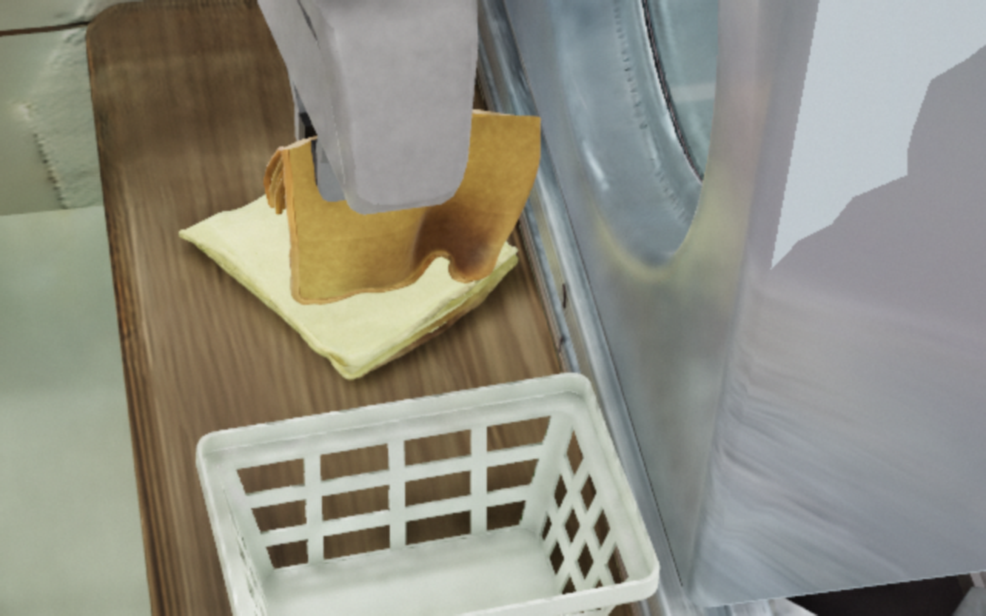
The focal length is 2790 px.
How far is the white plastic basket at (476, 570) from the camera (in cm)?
100.4
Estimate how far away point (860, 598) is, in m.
1.054
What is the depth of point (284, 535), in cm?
103.0
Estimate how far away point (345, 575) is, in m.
1.040
